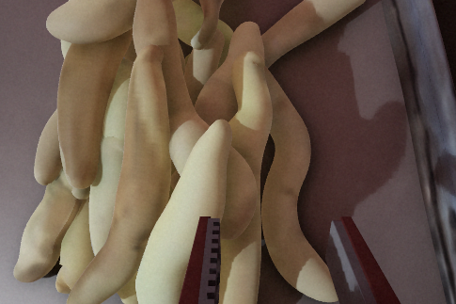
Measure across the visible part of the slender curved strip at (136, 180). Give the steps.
Actual size: about 12.4 cm
Edge pixels: (103, 302), (164, 83)
Size in the image = sqrt((164 - 103)^2 + (302 - 83)^2) = 227 px
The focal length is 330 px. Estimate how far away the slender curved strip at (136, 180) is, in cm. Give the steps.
Depth = focal length * actual size / size in the image = 330 * 12.4 / 227 = 18.0 cm
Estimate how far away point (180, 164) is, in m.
0.164
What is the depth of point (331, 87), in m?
0.241
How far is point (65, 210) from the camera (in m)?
0.213
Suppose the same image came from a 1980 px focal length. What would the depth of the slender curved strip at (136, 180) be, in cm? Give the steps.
Depth = focal length * actual size / size in the image = 1980 * 12.4 / 227 = 108.2 cm
